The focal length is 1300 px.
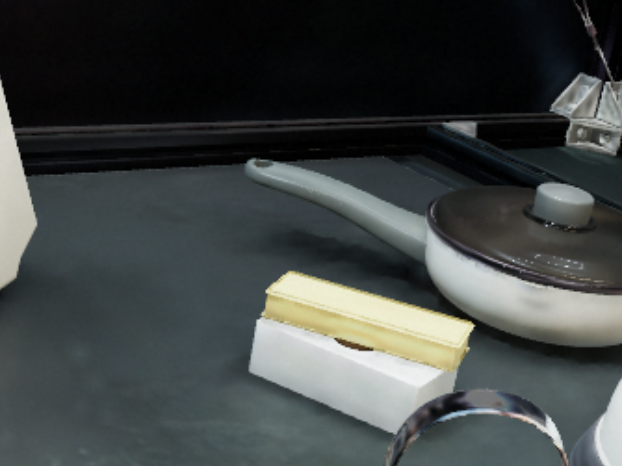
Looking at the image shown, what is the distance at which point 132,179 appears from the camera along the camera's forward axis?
2.250 ft

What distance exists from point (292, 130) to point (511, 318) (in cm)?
25.1

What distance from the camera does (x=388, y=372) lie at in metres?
0.460

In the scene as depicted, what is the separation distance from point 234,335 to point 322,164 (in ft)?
0.866

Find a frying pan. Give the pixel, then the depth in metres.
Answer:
(401, 229), 0.595 metres

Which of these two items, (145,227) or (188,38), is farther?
(188,38)

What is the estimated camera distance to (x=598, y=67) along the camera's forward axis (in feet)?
3.056

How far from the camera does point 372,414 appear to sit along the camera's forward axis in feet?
1.527

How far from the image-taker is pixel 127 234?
60.8cm

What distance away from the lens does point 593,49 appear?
3.040 ft

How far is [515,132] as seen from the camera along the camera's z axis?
891 mm

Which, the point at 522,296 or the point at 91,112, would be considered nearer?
the point at 522,296

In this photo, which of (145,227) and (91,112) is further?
(91,112)

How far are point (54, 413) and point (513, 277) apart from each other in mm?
202

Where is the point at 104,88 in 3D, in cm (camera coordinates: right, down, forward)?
(-10.9, -7.7, 70.0)

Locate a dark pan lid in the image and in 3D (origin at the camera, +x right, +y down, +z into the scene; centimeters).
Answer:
[535, 220], at (10.0, -0.6, 57.6)

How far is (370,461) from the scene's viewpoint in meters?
0.443

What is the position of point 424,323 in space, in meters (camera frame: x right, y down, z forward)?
(0.042, 0.034, 0.478)

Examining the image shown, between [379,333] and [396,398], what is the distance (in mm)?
26
